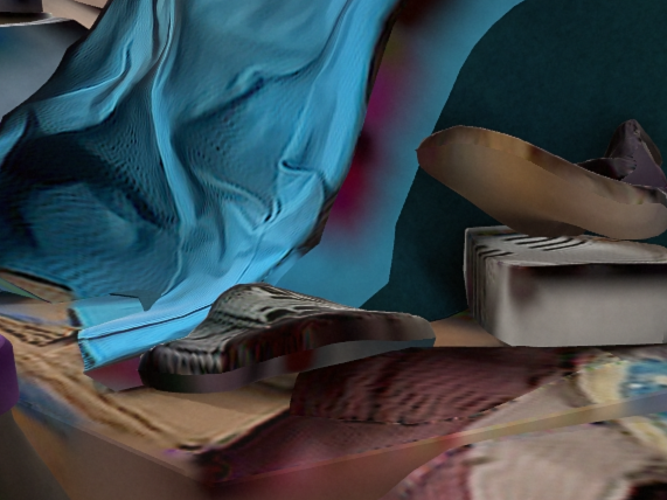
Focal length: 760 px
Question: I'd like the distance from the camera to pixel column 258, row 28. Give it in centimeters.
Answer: 40.8

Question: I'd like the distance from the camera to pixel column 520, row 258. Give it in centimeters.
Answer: 33.7

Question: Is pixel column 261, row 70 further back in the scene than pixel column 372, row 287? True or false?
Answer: True

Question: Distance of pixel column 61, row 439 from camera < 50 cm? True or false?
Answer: True

